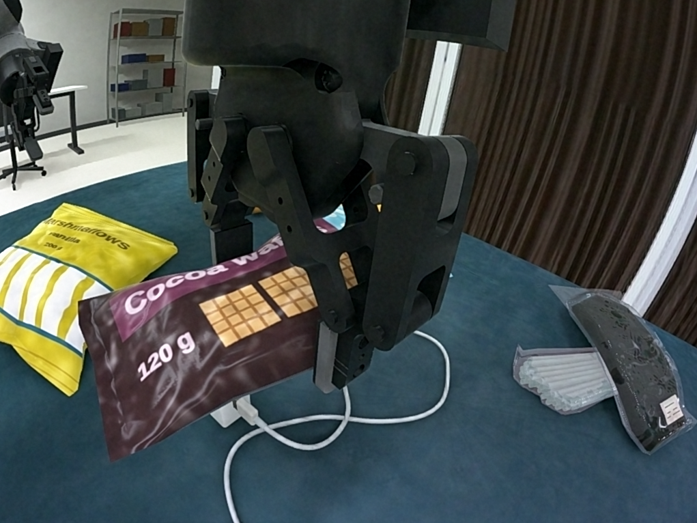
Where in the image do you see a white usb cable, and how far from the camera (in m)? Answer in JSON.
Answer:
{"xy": [406, 419], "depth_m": 0.241}

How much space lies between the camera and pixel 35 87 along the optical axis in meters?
0.28

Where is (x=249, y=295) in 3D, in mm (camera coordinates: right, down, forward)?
(-39, 13, 133)

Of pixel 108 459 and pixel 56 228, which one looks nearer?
pixel 108 459

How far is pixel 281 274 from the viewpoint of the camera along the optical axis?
0.15 meters

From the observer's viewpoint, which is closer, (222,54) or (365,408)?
(222,54)

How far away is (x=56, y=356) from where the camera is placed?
20.4 centimetres

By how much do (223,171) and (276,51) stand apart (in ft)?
0.21

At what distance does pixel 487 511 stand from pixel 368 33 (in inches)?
10.51

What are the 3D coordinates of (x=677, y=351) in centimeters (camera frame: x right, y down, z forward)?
(51.4, 14.0, 35.2)

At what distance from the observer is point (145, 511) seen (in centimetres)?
14.5

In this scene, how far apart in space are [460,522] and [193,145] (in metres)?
0.27

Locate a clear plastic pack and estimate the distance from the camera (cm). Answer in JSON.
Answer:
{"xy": [566, 386], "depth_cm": 25.6}

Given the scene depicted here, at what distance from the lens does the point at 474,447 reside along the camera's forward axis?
0.23m

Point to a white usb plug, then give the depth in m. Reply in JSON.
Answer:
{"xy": [248, 410], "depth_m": 0.198}

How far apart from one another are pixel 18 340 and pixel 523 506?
1.400ft

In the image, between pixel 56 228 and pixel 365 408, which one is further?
pixel 56 228

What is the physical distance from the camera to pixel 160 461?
0.18m

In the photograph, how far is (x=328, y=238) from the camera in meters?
0.10

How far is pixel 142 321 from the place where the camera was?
0.402ft
